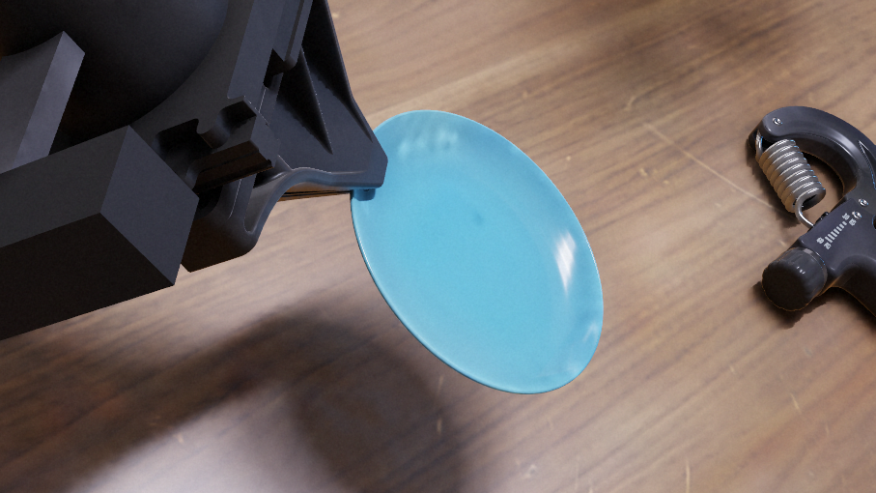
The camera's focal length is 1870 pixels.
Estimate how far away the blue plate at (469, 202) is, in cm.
57.7
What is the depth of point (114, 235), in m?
0.39
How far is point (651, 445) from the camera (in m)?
0.67
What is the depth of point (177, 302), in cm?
61.6
